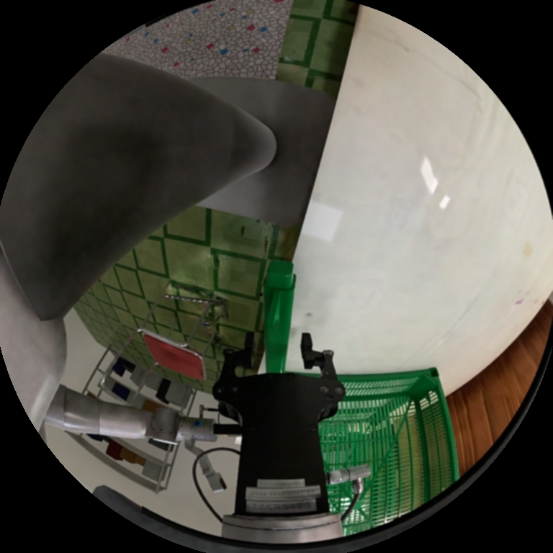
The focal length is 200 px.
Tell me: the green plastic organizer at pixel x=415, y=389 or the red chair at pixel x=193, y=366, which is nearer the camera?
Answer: The green plastic organizer.
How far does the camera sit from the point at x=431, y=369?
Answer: Approximately 9.0 inches.
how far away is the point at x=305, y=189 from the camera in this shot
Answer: Approximately 22.3 inches.
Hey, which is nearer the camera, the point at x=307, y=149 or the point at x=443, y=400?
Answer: The point at x=443, y=400.
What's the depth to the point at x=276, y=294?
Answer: Approximately 5.2 inches.
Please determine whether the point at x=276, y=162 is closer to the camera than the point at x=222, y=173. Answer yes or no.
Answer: No.
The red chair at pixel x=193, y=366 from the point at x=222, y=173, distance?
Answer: Approximately 43.5 inches.
